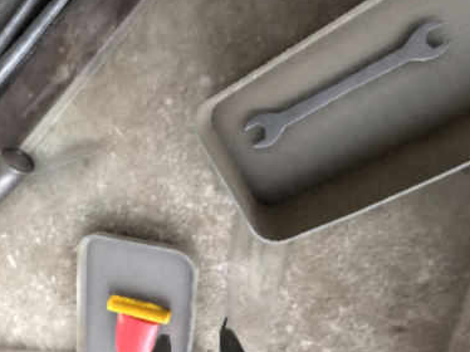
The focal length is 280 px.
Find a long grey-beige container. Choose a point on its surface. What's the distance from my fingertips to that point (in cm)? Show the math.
Where the fingertips would meet: pixel (195, 344), depth ~ 9.1 cm
Long grey-beige container: pixel (290, 186), depth ~ 16.2 cm
Ahead = object depth - fingertip depth = 16.2 - 9.1 = 7.1 cm
Right of the fingertips ~ 5.6 cm
Down from the fingertips ~ -4.9 cm
Distance = sqrt(ahead**2 + right**2 + down**2) = sqrt(7.1**2 + 5.6**2 + (-4.9)**2) = 10.3 cm
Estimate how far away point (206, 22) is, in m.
0.163
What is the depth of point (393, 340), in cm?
16.5
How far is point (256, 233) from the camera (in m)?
0.137
